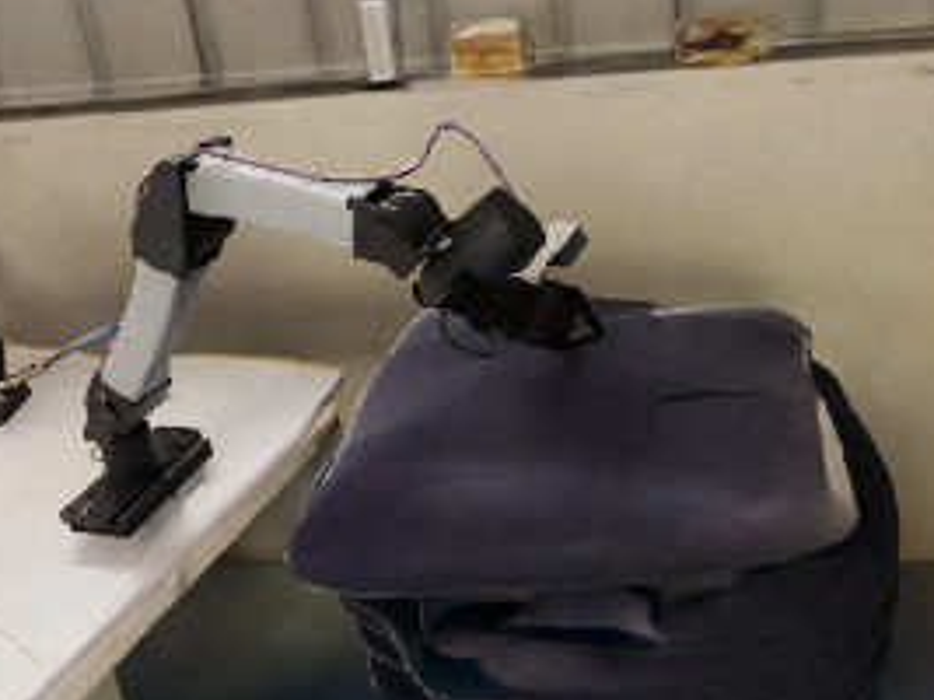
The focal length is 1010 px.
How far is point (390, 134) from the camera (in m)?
1.86
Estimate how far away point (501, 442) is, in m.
1.00
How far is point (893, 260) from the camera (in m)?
1.88
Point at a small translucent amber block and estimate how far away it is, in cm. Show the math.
Pixel: (715, 36)
Edge pixels: (675, 38), (755, 38)
Apparent span = 755 − 675 = 80 px
True span ≈ 13.7 cm
Distance = focal length × true span ÷ apparent span = 1010 × 13.7 ÷ 80 = 173.0 cm
